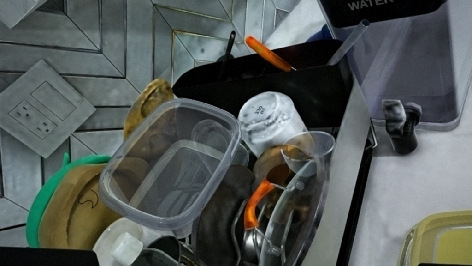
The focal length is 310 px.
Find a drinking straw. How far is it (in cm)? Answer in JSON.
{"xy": [350, 43], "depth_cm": 30.6}
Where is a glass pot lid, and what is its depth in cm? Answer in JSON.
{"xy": [300, 216], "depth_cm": 25.2}
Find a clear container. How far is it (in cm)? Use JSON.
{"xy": [164, 147], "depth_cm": 38.9}
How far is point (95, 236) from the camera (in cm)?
36.9
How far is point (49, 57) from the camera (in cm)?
53.5
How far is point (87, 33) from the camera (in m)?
0.568
